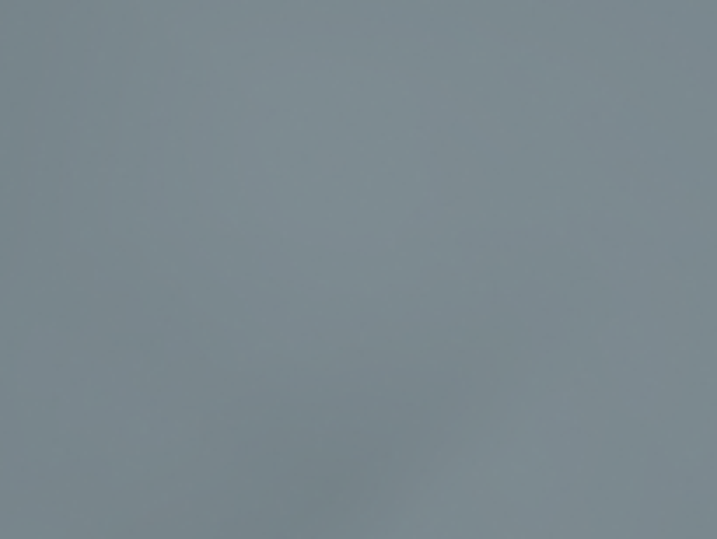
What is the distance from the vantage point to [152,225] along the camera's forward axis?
3270 mm

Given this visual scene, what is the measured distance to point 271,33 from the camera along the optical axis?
10.398 feet

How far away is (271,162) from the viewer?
3.225 meters

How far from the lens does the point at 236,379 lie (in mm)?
3327

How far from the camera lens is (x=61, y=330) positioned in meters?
3.331

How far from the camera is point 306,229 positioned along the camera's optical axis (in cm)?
324.9

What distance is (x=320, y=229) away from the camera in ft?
10.651

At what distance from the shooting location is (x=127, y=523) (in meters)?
3.412

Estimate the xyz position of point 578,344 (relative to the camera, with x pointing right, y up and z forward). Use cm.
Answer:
(13.7, -4.7, 326.0)

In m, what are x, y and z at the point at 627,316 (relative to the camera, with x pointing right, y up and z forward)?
(0.166, -0.029, 3.240)

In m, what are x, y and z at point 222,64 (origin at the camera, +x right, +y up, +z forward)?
(-0.083, 0.124, 3.190)

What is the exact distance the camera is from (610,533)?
334.1 centimetres
